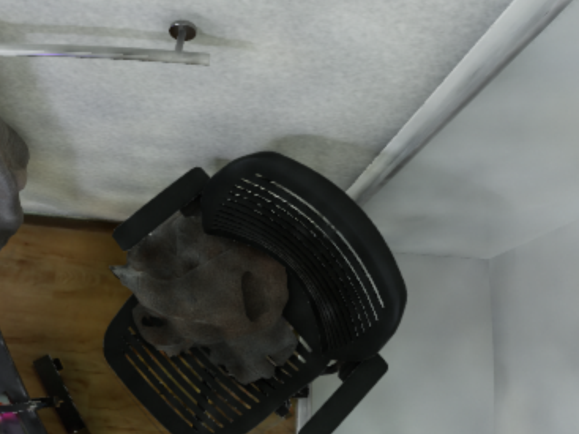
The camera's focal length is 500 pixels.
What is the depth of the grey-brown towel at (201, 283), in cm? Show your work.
Real span ≈ 24.3 cm
Endpoints: (175, 331), (227, 238)
Span in pixels = √((227 − 175)² + (331 − 238)²) = 107 px
Distance from the camera = focal length × real span ÷ span in pixels = 500 × 24.3 ÷ 107 = 113.6 cm
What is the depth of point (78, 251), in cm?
155.7
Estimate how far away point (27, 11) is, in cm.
60.4
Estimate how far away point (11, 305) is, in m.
1.438
